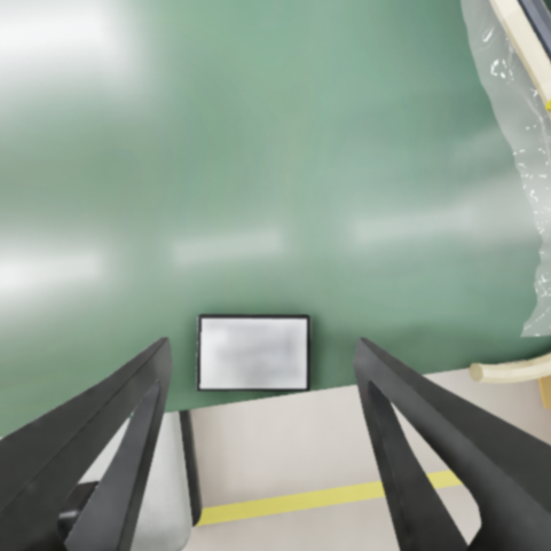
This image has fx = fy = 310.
the surface at (442, 102) observed depth	0.148 metres
closest between the surface at (426, 527) and the small rectangular block located at (243, 359)	the surface at (426, 527)
the surface at (1, 329) depth	0.137 metres
the surface at (269, 146) depth (from camera)	0.143 metres
